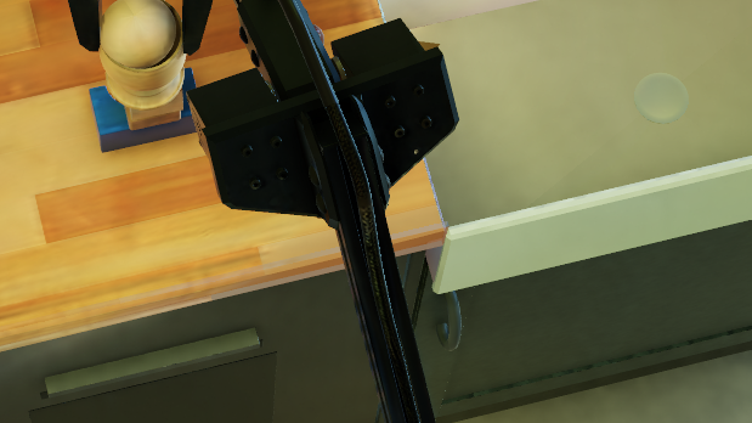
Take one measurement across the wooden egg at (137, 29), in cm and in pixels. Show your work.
Real size: about 4.0 cm
Edge pixels: (104, 13), (171, 47)
Size in pixels = sqrt((171 - 104)^2 + (47 - 13)^2) = 75 px
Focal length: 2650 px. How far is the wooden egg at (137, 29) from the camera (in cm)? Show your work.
Distance = focal length * real size / size in pixels = 2650 * 4.0 / 75 = 141.3 cm
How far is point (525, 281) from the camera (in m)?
1.714
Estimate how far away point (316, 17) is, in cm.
156.1
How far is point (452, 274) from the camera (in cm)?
158.2
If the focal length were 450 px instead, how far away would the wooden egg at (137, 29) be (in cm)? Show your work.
Distance = focal length * real size / size in pixels = 450 * 4.0 / 75 = 24.0 cm
